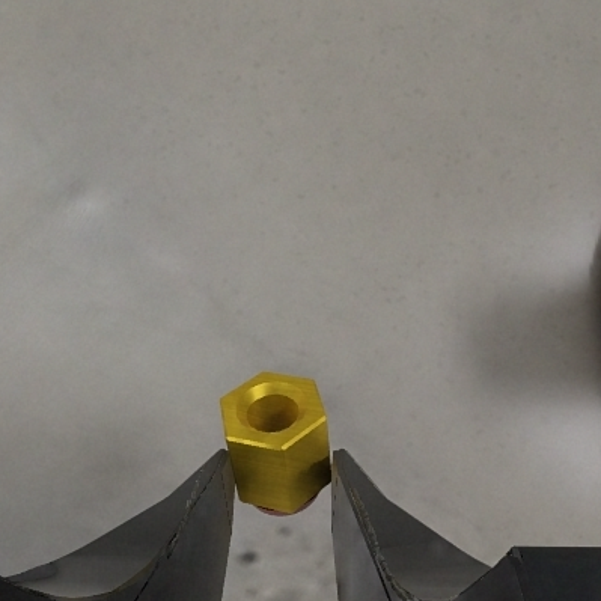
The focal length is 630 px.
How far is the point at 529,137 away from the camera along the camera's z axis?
27.9cm

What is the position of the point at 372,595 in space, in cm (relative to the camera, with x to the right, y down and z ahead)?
(0.9, 3.9, 8.1)

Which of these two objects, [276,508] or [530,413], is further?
[530,413]

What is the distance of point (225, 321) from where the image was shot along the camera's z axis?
26.8 centimetres

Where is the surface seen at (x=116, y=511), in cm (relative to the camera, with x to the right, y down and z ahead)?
(-7.6, 8.7, 25.6)

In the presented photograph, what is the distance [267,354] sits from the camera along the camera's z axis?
26.5cm

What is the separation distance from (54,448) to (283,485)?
0.16m

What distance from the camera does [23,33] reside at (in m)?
0.29

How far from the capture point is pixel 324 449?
0.450ft

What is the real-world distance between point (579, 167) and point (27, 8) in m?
0.25

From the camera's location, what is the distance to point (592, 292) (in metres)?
0.27

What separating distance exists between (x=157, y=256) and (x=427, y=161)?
12.4 centimetres

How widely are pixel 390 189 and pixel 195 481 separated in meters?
0.19

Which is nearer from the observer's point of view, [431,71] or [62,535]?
[62,535]

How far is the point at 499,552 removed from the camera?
253 mm

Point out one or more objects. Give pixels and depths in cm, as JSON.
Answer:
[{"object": "yellow hexagonal block", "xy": [258, 437], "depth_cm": 12.9}]

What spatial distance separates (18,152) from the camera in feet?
0.91
